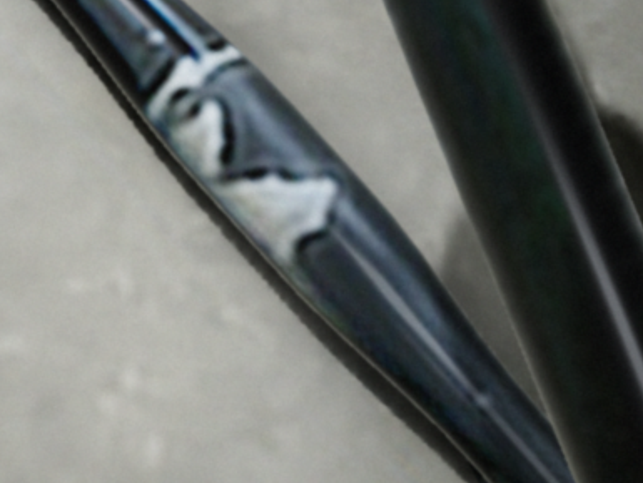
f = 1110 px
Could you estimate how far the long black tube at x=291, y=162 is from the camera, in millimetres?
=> 262 millimetres
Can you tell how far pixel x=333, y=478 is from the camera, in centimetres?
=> 27.7 centimetres
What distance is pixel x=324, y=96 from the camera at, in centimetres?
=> 30.1 centimetres
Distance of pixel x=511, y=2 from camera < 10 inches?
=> yes
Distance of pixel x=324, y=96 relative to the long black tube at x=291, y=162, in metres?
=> 0.046 metres
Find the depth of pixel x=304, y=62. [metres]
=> 0.302 metres
